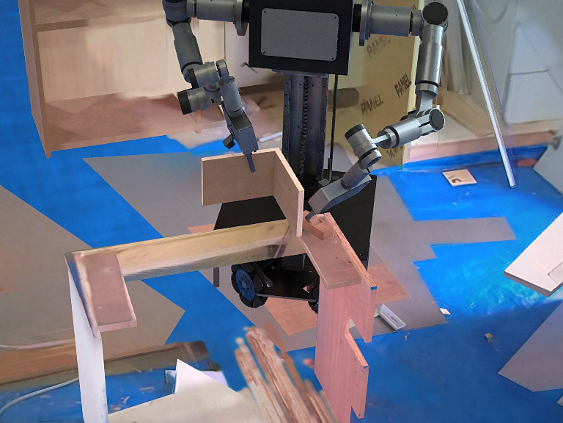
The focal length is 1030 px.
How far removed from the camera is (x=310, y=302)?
133.43 inches

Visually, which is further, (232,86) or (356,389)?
(356,389)

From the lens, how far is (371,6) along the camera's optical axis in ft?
9.54

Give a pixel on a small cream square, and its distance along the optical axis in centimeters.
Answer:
[457,178], 422.9 centimeters

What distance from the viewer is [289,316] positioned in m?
3.48

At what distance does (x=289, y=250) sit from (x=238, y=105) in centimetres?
49.9

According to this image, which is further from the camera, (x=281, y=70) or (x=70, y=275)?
(x=281, y=70)

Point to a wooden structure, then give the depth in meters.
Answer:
(110, 301), 2.574 meters

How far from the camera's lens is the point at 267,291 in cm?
334.2

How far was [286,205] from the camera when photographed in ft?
9.02

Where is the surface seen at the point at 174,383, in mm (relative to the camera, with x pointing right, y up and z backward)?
(-327, -523, -3135)

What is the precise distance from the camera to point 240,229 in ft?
9.33

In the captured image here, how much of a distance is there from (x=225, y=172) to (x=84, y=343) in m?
0.58

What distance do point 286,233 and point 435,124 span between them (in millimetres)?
518

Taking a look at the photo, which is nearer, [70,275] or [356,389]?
[70,275]

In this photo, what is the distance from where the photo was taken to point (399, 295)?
3592 mm

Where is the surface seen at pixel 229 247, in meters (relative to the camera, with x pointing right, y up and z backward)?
(-0.146, -0.099, -2.864)

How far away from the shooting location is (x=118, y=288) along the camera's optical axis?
2618mm

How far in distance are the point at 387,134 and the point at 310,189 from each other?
0.90 metres
